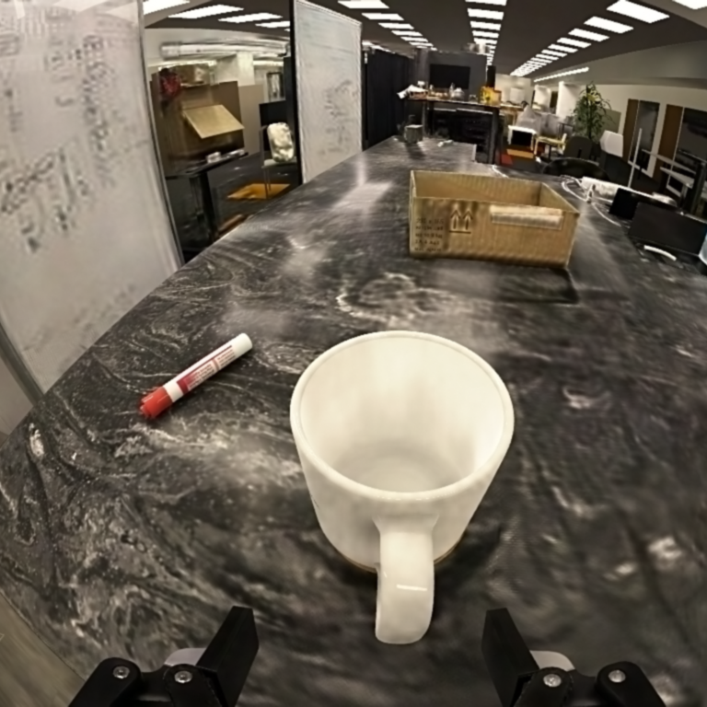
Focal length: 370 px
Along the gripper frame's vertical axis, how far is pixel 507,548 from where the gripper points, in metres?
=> Go 0.016 m down.
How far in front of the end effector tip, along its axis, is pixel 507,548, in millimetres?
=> 78 mm forward.
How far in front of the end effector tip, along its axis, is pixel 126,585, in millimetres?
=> 49 mm forward.
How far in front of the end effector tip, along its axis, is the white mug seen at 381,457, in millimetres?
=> 104 mm forward.
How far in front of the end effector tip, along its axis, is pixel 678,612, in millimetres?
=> 23 mm forward.
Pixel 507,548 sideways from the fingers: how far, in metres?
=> It's 0.084 m to the right.
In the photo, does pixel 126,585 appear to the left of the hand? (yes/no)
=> yes
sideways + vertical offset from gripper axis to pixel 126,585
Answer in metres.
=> It's 0.156 m to the left and 0.044 m down in the gripper's frame.
